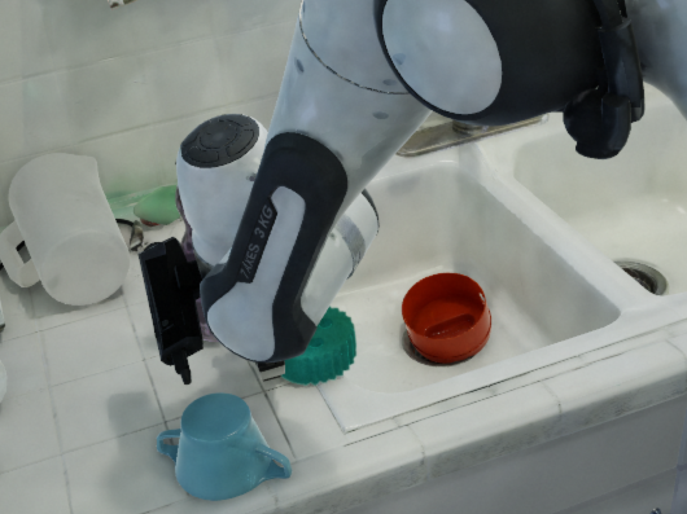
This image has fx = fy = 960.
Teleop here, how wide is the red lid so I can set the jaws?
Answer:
Around 0.4 ft, I'd say.
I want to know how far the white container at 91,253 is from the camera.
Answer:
Approximately 3.9 ft.
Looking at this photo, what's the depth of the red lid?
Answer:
That's 4.7 ft.
